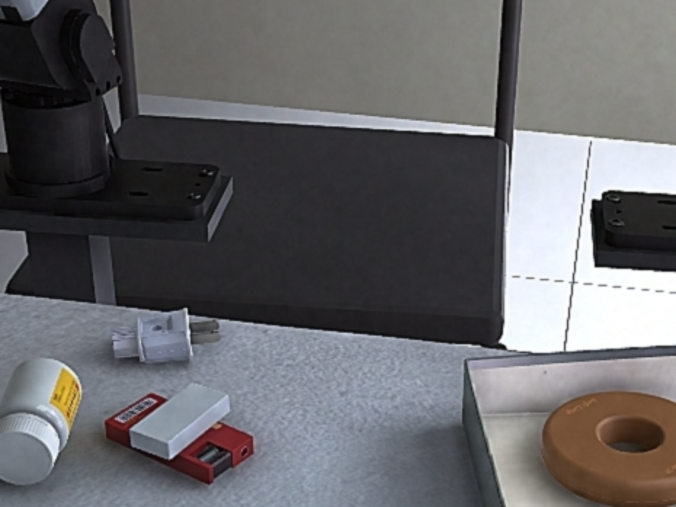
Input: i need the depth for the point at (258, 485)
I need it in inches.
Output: Measured from the camera, the point at (258, 485) is 25.6 inches away.
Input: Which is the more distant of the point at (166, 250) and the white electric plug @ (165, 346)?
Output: Checking the point at (166, 250) against the white electric plug @ (165, 346), the farther from the camera turns out to be the point at (166, 250).
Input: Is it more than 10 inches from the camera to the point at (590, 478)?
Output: Yep
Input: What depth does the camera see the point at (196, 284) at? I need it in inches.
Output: The point at (196, 284) has a depth from the camera of 42.9 inches.
